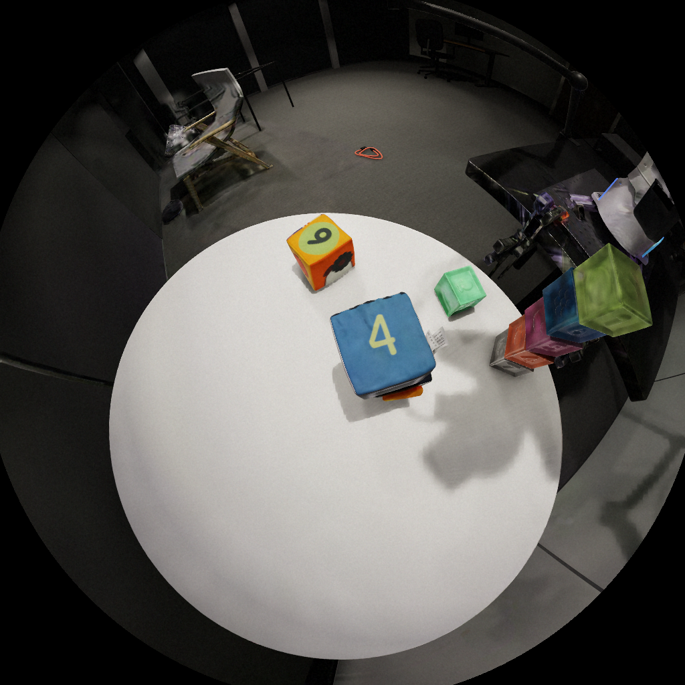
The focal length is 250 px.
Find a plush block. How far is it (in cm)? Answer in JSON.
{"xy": [376, 336], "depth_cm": 21.5}
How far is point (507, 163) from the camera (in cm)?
35.3
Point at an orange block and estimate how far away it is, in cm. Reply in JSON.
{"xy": [516, 351], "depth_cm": 26.0}
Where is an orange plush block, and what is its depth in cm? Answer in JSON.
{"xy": [324, 261], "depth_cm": 34.7}
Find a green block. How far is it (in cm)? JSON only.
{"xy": [459, 297], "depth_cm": 32.7}
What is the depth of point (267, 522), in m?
0.320
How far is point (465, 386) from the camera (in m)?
0.340
